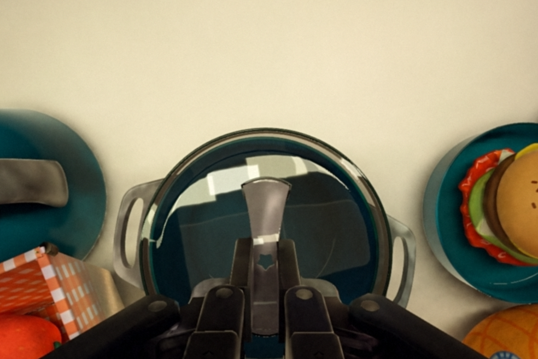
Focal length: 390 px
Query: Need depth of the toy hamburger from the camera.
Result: 20.7cm.
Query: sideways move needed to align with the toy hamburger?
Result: 13.9cm right.
